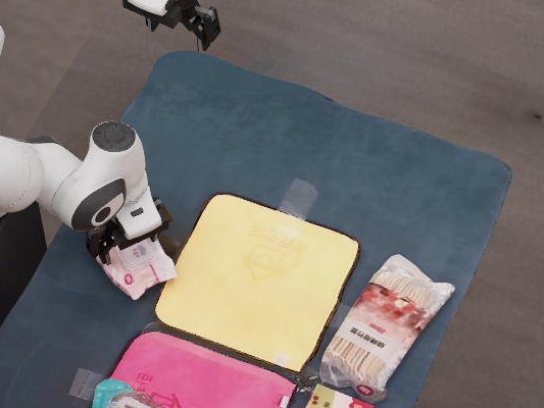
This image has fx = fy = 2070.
How far is the yellow mat at (278, 286) from me, looking through this camera?

3.6 meters

Distance between the point at (291, 287) and the point at (159, 15) please

0.6 meters

The yellow mat at (278, 286) is how far from the point at (153, 15)?

0.6 meters

Please determine how far apart the point at (258, 403) and the point at (422, 325) are.

0.3 meters

How far does the point at (309, 292) lie from the point of view of this shot?

3.5 meters

How far is the point at (309, 292) to the point at (240, 376)?

0.2 meters

